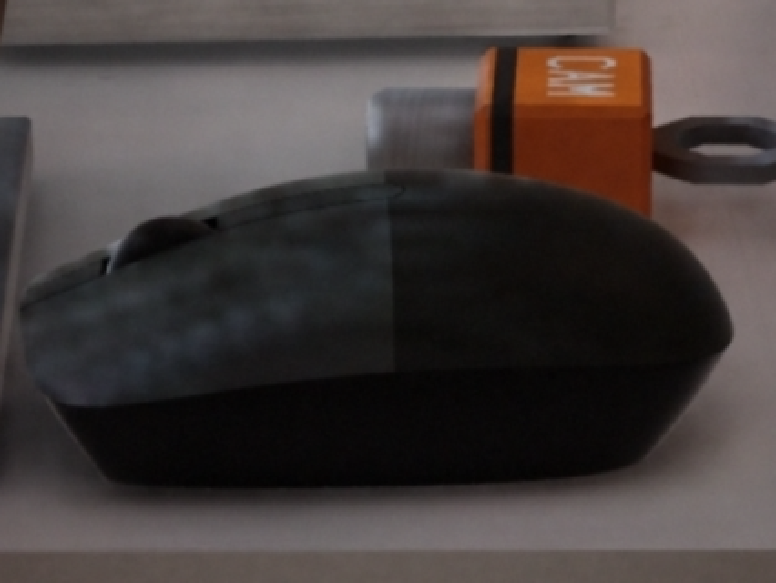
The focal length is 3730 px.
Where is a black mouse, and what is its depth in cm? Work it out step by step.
Pixel: (596, 306)
Endpoints: (20, 337), (731, 319)
Apparent size = √((731 - 20)² + (337 - 319)²) = 711 px
Physical size ≈ 11.0 cm
Depth = focal length · physical size / apparent size = 3730 · 11.0 / 711 = 57.7 cm
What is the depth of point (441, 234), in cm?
56.9
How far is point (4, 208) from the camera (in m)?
0.663
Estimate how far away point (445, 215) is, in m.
0.574
